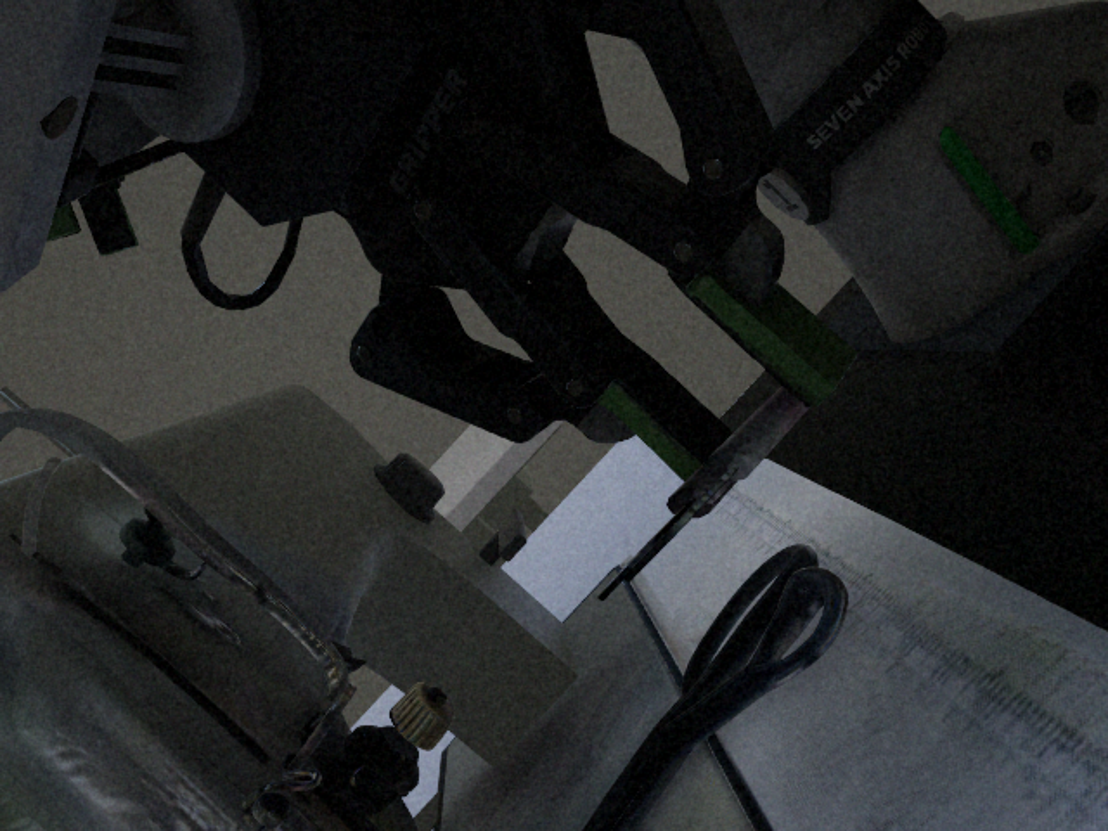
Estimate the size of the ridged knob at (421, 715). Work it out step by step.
True size: about 1.6 cm
Endpoints: (402, 697), (443, 735)
Size in the image = sqrt((443 - 402)^2 + (735 - 697)^2) = 56 px
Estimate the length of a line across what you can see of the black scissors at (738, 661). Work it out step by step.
True size: about 14.0 cm
Endpoints: (602, 798), (830, 571)
Size in the image = sqrt((830 - 602)^2 + (798 - 571)^2) = 322 px
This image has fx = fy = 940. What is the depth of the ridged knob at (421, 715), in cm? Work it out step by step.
Depth = focal length * true size / size in the image = 940 * 1.6 / 56 = 26.9 cm
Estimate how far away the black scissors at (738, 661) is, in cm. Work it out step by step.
Depth = focal length * true size / size in the image = 940 * 14.0 / 322 = 40.9 cm
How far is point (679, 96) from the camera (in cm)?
19.7
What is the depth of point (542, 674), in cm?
56.1
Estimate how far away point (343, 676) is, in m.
0.229
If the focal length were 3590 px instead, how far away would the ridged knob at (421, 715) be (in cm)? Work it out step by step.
Depth = focal length * true size / size in the image = 3590 * 1.6 / 56 = 102.6 cm
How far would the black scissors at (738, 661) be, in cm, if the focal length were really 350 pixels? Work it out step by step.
Depth = focal length * true size / size in the image = 350 * 14.0 / 322 = 15.2 cm
